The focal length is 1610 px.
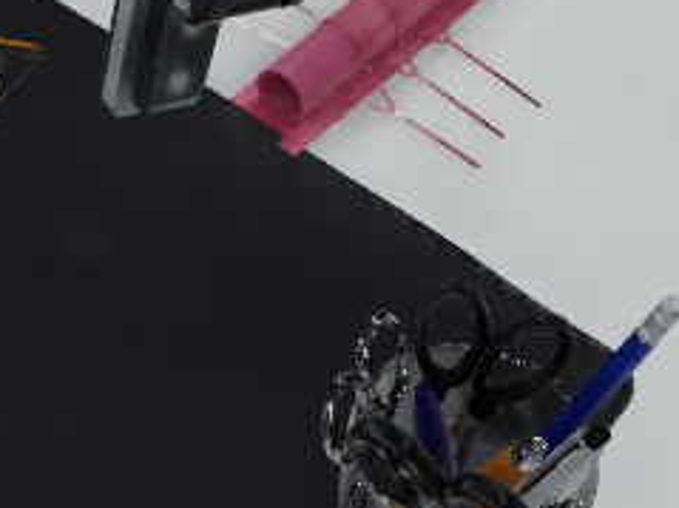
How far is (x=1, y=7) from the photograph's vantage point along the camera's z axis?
756mm

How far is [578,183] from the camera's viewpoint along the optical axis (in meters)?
0.731

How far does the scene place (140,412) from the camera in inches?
24.34

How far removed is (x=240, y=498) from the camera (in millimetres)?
602

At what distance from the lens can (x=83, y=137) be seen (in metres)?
0.710

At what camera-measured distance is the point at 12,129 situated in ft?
2.325
